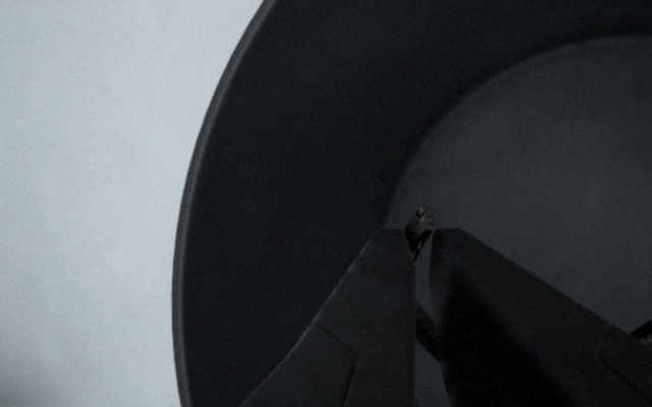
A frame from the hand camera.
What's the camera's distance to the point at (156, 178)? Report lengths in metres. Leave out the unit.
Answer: 0.317
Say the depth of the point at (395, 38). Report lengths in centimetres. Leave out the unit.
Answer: 19.4
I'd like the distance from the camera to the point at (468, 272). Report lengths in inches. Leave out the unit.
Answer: 3.1
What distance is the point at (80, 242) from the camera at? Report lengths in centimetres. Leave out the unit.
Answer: 32.8
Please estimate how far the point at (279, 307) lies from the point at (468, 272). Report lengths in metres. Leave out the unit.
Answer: 0.112
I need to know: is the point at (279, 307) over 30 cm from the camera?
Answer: nope
